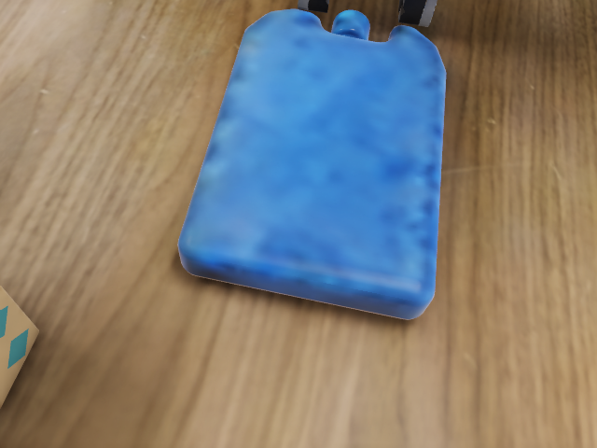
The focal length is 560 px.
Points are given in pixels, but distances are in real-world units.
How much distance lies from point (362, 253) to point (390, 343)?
34 mm

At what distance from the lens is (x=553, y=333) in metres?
0.201

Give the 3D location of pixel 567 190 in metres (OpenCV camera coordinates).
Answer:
(0.114, -0.014, 0.236)

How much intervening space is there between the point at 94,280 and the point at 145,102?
86 millimetres

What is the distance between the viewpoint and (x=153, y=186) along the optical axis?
22.0cm

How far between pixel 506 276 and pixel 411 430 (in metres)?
0.071

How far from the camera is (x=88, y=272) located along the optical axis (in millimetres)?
198

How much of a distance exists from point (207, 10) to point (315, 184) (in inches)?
5.14

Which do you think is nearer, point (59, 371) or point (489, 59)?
point (59, 371)

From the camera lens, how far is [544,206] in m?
0.230

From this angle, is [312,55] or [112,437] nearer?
[112,437]

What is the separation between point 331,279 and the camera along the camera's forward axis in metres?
0.182

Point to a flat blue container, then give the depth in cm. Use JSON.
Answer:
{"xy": [284, 203], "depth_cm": 19.5}

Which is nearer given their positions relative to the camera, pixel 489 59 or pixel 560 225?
pixel 560 225

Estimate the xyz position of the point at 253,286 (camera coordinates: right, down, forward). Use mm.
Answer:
(-16, 22, 193)

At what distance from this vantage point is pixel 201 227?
0.613 ft

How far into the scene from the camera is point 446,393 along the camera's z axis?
0.610ft

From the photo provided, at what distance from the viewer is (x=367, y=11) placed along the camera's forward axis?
0.941 feet
